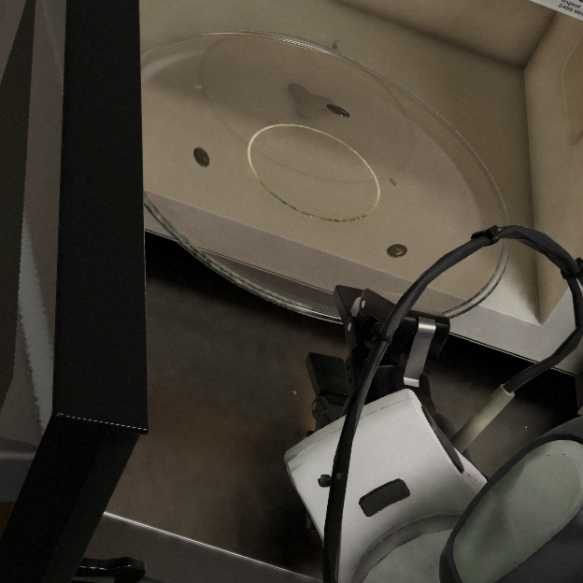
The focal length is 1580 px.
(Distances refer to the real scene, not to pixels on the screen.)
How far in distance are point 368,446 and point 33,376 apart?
198 mm

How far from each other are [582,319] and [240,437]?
245 millimetres

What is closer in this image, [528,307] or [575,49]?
[528,307]

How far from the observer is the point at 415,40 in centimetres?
113.1

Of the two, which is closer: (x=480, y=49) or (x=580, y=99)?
(x=580, y=99)

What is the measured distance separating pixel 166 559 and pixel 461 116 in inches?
16.31

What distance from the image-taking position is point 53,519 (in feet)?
1.614

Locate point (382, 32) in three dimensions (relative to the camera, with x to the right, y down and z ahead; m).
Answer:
(0.065, -0.184, 1.122)

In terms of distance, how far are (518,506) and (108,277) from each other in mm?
190

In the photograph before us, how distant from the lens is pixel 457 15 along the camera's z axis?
113.2 centimetres

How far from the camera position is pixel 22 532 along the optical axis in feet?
1.624

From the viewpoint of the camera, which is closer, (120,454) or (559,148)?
(120,454)

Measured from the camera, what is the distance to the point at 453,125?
107.3 centimetres

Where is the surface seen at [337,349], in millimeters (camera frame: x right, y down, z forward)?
(28, 35, 946)

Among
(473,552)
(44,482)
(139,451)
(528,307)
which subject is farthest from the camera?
(528,307)

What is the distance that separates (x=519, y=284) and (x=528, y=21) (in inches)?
9.82

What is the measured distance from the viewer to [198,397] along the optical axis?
0.876 metres

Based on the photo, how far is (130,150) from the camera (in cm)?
55.5

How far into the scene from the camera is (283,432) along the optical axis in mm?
882

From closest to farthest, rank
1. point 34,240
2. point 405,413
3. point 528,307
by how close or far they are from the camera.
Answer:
point 34,240
point 405,413
point 528,307

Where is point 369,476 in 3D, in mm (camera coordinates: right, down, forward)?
(33, 78, 662)

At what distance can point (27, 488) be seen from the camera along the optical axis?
480mm

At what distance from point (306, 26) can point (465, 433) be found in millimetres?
465
